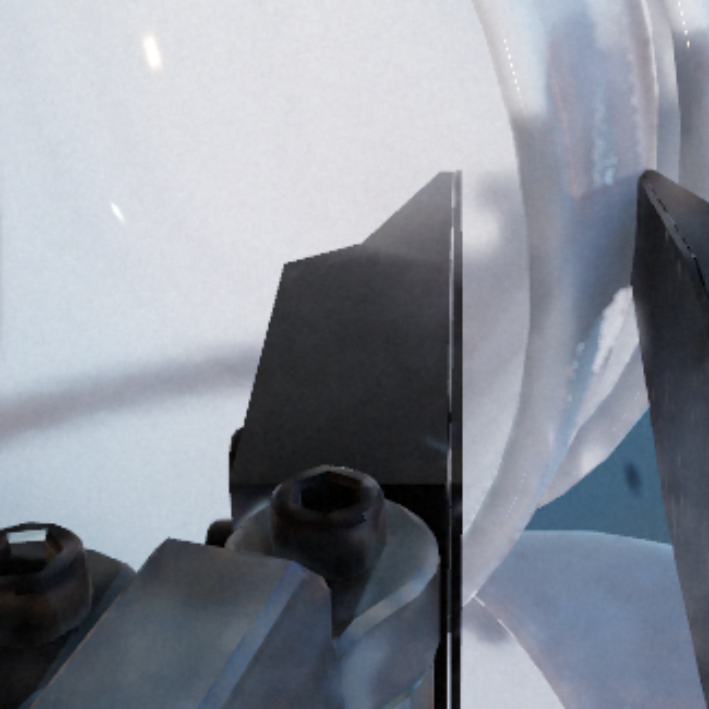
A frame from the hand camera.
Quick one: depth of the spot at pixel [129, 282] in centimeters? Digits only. 19.2
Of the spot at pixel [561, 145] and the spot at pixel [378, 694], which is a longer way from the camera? spot at pixel [561, 145]
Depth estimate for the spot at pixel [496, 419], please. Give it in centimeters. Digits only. 15.4
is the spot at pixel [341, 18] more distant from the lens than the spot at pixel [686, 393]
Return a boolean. True
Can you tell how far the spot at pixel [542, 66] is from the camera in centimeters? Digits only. 10.1
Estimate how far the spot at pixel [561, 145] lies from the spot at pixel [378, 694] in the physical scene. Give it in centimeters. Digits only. 5.1
